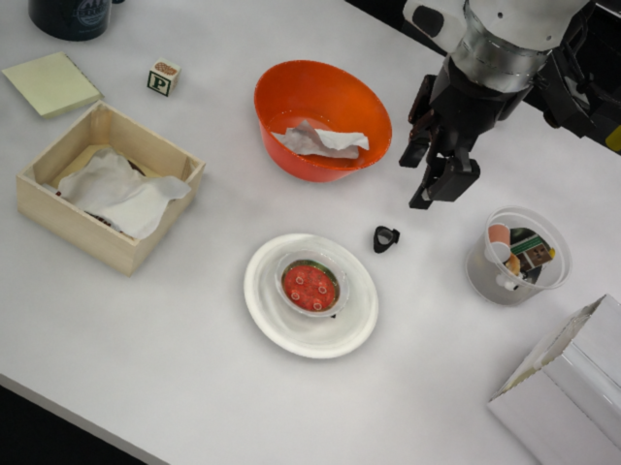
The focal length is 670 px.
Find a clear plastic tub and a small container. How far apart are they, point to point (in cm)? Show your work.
Clear plastic tub: at (481, 274), depth ≈ 79.0 cm
Small container: at (297, 271), depth ≈ 72.9 cm
Difference in the image plane ≈ 21.8 cm
Depth difference = 79.0 − 72.9 = 6.1 cm
Straight-line distance = √(difference in the image plane² + depth difference²) = √(21.8² + 6.1²) = 22.6 cm
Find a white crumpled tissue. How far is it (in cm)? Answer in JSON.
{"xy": [334, 147], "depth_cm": 80.6}
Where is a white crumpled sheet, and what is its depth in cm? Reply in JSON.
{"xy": [120, 194], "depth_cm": 67.2}
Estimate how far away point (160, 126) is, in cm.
79.5
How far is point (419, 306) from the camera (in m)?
0.772
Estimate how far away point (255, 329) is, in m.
0.687
